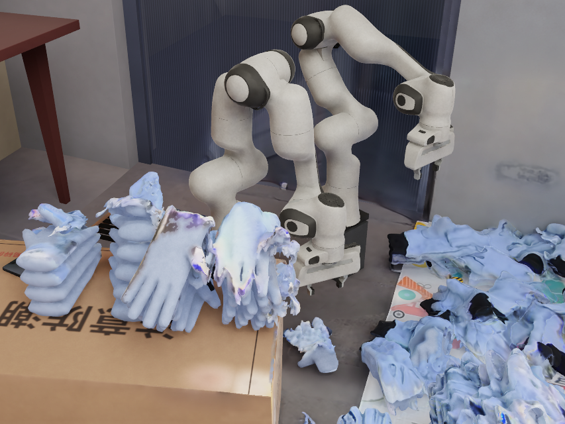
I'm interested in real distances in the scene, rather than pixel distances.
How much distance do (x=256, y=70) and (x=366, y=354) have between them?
899 mm

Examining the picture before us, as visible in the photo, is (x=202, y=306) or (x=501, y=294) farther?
(x=501, y=294)

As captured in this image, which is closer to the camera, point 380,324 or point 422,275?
point 380,324

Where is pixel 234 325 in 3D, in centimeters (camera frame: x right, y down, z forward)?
(-10.4, 24.4, 142.6)

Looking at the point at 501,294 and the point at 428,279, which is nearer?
the point at 501,294

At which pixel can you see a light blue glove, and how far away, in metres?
[322,352], 1.975 metres

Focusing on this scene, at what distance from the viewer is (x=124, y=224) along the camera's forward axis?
4.572 feet

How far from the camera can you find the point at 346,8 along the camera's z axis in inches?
79.20

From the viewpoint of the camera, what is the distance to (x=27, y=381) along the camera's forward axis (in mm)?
1275

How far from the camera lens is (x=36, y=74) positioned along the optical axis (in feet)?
8.066

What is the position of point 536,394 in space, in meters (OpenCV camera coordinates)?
(0.545, 0.392, 1.446)

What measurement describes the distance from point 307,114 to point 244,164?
11.13 inches

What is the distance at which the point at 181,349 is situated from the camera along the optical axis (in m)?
1.354

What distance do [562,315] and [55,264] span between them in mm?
1531

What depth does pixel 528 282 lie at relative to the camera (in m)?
2.230

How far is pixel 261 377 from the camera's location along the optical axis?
129.4 cm

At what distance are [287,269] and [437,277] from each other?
1.113 meters

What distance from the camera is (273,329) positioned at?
1420 mm
